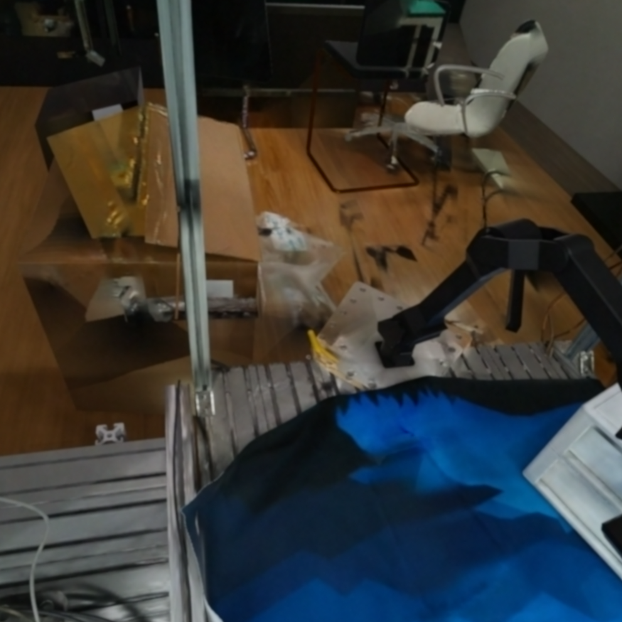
Operator: What depth would a depth sensor at the camera report for the spot at (534, 510)? In millimeters, please.
Robot: 800 millimeters
Operator: What distance separates the spot at (82, 579) from the camera? In millimeters, please.
Robot: 583 millimeters
Operator: How far from the camera would you say the spot at (236, 514) is? In millimeters, please.
Robot: 718 millimeters
